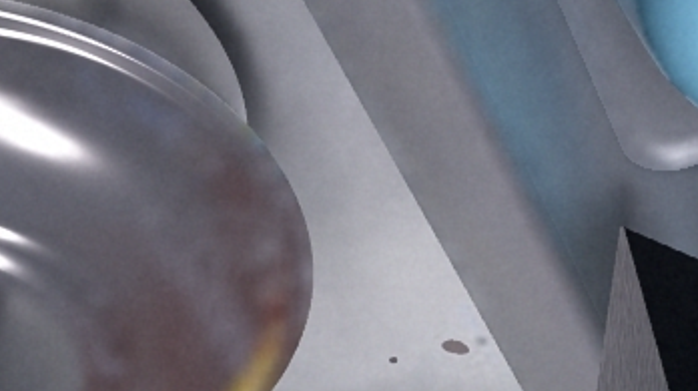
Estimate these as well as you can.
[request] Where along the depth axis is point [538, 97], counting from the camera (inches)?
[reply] 12in
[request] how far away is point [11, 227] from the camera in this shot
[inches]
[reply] 8in
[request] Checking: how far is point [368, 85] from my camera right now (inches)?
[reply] 10in
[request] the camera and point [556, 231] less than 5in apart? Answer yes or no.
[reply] no
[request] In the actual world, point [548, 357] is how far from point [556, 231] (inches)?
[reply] 1in
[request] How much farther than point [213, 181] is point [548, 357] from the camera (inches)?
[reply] 3in
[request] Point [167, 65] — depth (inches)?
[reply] 8in
